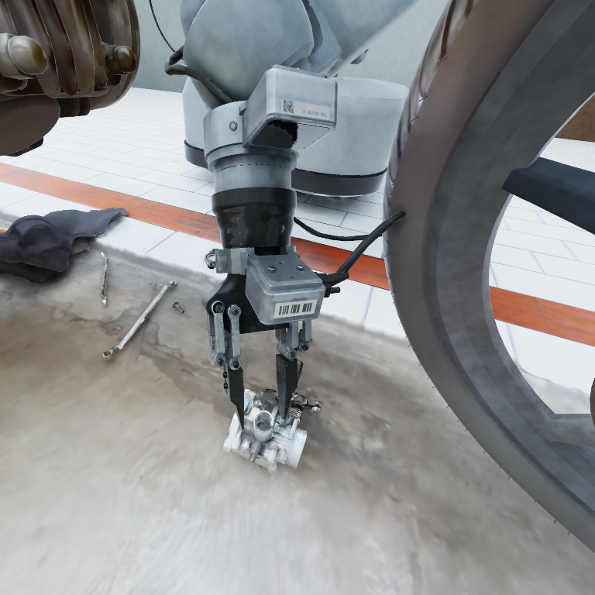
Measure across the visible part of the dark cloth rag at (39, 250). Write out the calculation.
Real size ≈ 13.0 cm
Endpoints: (26, 215), (50, 279)
Apparent size = √((50 - 26)² + (279 - 215)²) = 68 px
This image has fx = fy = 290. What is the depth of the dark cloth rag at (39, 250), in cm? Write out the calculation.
Depth = focal length × real size / apparent size = 290 × 13.0 / 68 = 55.4 cm
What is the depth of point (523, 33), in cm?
12.0
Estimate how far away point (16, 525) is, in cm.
26.9
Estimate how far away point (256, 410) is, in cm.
29.1
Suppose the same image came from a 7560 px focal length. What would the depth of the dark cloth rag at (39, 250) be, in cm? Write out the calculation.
Depth = focal length × real size / apparent size = 7560 × 13.0 / 68 = 1445.3 cm
